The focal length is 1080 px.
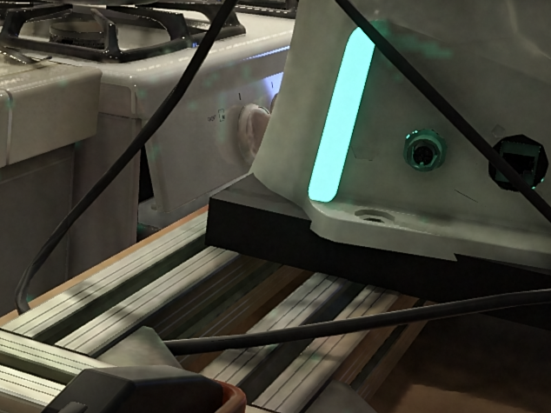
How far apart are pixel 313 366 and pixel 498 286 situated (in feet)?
0.33

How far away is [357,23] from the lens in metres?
0.43

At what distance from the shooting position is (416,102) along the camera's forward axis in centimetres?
44.9

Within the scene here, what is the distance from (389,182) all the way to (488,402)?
3.87 inches

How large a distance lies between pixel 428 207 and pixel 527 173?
42 mm

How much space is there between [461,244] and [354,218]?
0.142 ft

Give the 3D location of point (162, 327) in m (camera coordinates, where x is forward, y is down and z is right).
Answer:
(0.406, 0.046, -0.043)

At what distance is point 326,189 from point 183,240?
6.8 centimetres

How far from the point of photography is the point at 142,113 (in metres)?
0.82

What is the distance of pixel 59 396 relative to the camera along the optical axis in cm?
23.6

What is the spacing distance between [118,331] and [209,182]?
21.10 inches

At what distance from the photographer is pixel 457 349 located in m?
0.50

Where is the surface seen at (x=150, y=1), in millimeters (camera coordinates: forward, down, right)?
(1016, -194, -118)

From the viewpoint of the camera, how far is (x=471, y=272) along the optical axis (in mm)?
436

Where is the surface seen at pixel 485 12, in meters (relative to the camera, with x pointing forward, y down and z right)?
(0.443, -0.077, 0.083)

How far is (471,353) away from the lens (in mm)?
493

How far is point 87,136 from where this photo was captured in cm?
81.8

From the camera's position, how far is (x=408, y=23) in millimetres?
444
